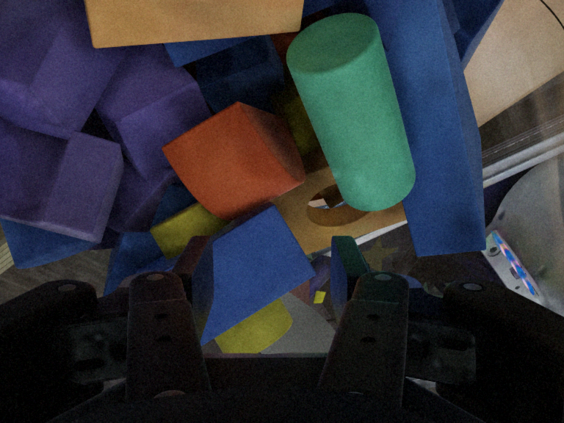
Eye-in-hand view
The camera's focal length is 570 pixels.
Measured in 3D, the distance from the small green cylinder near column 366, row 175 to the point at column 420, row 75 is 53 mm.
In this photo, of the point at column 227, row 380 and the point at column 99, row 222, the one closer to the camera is the point at column 227, row 380.
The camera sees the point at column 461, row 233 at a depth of 276 mm.
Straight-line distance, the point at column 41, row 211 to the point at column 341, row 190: 123 mm.
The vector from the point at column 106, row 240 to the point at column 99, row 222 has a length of 77 mm.
